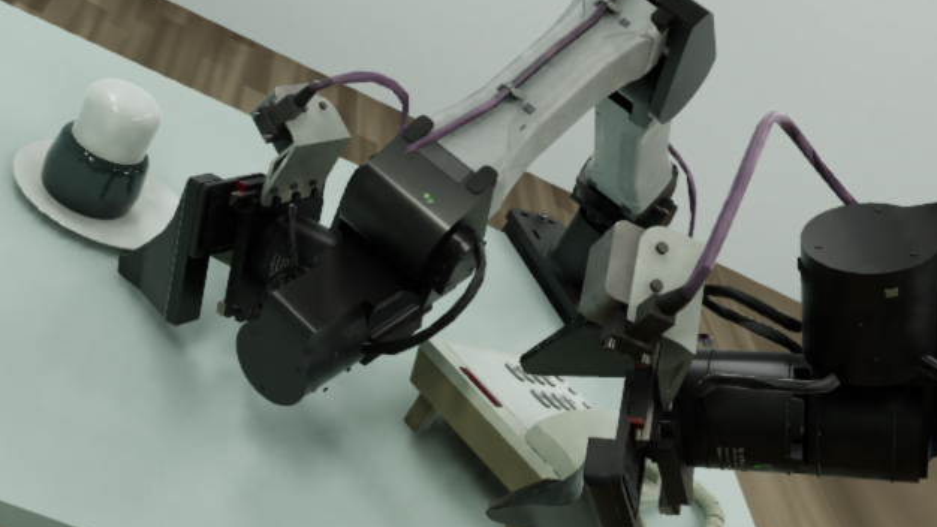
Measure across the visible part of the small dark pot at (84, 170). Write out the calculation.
Actual size ≈ 7.1 cm
Opposite edges: (46, 153), (138, 196)
Size in pixels = sqrt((138 - 46)^2 + (196 - 153)^2) = 102 px
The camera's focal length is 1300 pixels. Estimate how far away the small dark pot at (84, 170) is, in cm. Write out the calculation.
Depth = focal length * actual size / size in pixels = 1300 * 7.1 / 102 = 90.5 cm
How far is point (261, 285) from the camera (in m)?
0.86
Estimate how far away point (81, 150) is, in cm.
91.3
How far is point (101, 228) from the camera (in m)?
0.94
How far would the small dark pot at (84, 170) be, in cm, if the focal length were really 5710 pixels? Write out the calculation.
Depth = focal length * actual size / size in pixels = 5710 * 7.1 / 102 = 397.5 cm
